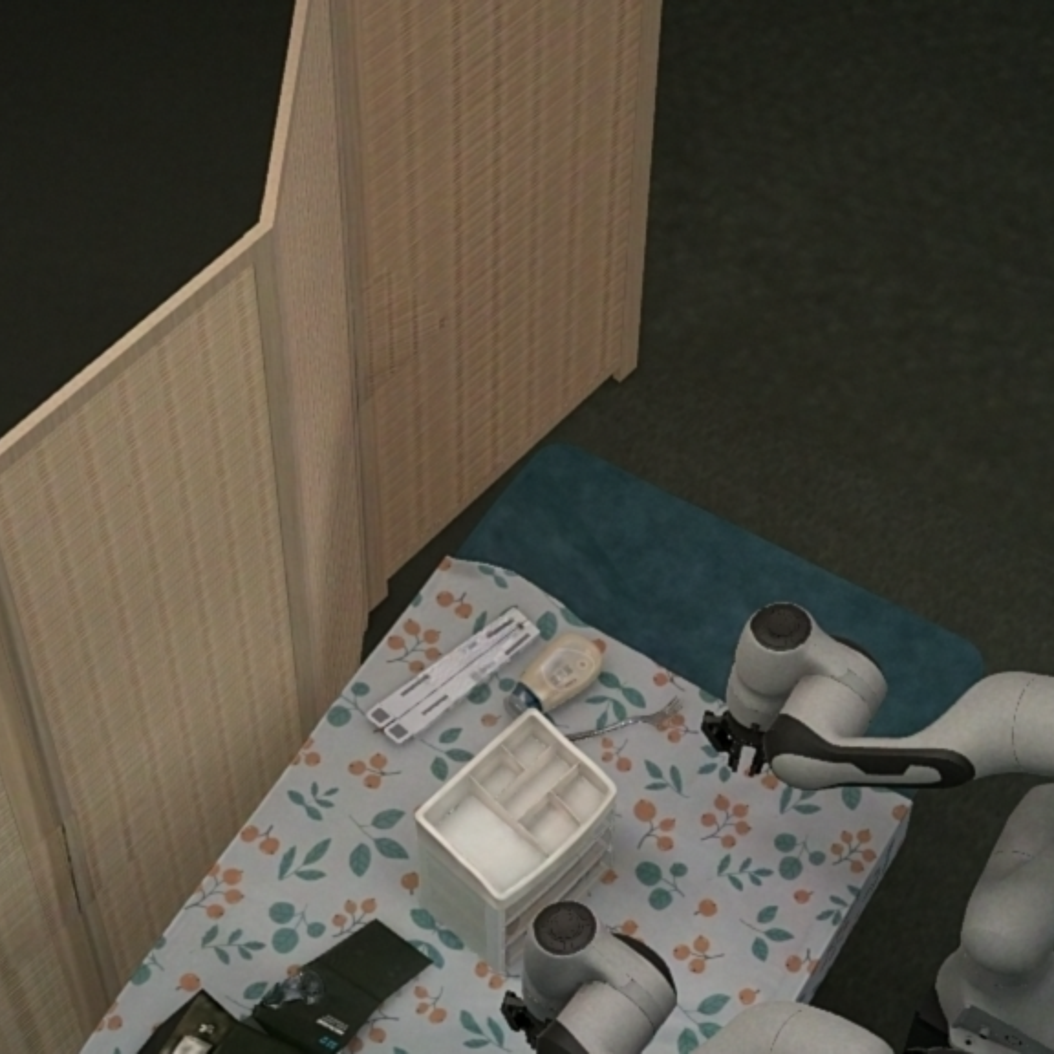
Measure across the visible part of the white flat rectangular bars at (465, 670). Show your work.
True size ≈ 26.2 cm
Edges: (384, 729), (532, 623)
Size in pixels = √((532 - 384)² + (729 - 623)²) = 182 px
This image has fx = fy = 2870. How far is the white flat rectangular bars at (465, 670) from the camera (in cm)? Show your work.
Distance from the camera = focal length × true size / size in pixels = 2870 × 26.2 / 182 = 413.2 cm
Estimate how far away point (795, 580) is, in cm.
408.7
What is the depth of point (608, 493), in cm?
416.3
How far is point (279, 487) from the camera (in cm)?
355.4
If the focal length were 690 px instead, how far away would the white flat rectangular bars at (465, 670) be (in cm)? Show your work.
Distance from the camera = focal length × true size / size in pixels = 690 × 26.2 / 182 = 99.3 cm
